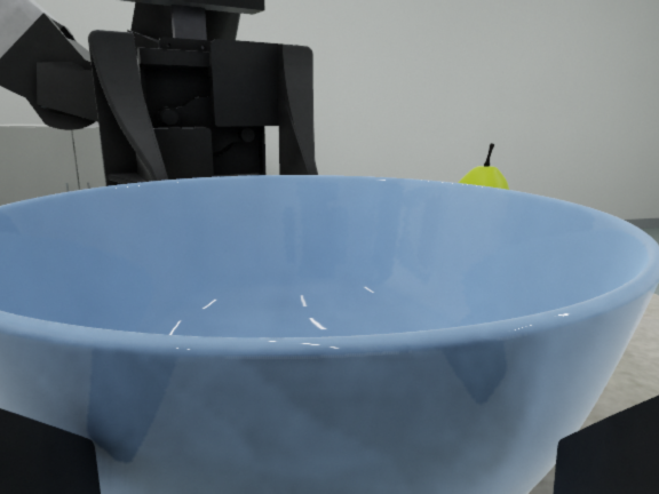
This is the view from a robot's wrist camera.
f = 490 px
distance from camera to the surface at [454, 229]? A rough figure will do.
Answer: around 9 in
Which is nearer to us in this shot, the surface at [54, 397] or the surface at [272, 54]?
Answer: the surface at [54, 397]
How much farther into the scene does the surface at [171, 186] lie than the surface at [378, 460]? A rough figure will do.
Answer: around 6 in
